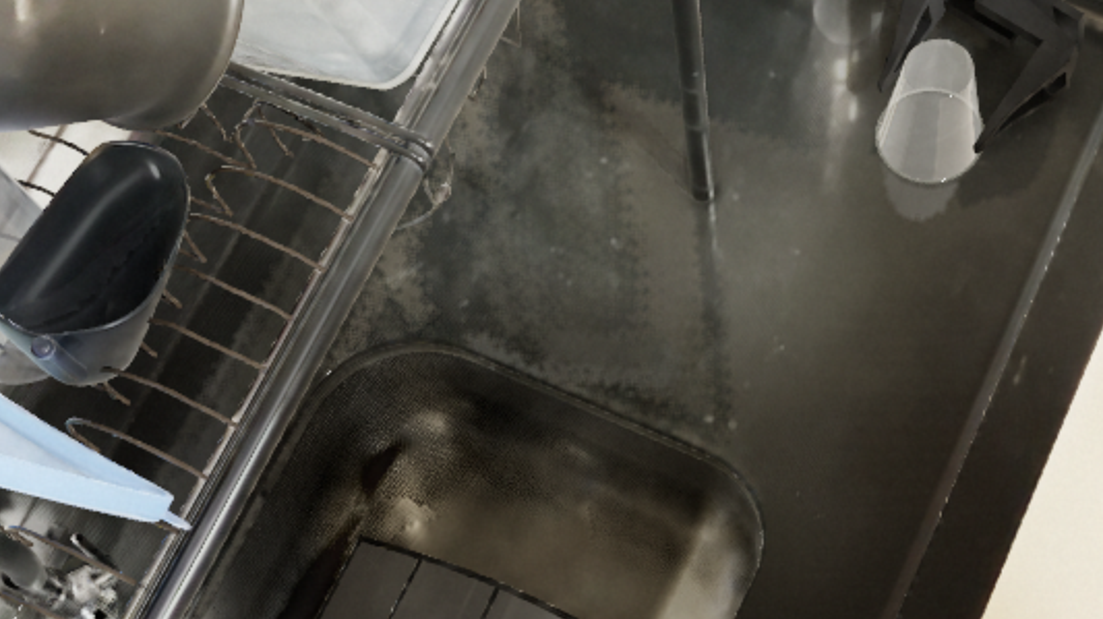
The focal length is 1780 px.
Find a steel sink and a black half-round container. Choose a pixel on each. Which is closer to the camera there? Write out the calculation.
Steel sink: pixel (551, 491), depth ≈ 126.9 cm
Black half-round container: pixel (46, 290), depth ≈ 70.1 cm
Comparison: 70.1 < 126.9
Closer to the camera: black half-round container
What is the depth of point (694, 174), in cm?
116.5
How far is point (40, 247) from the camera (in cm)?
68.7
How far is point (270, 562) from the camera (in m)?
1.227
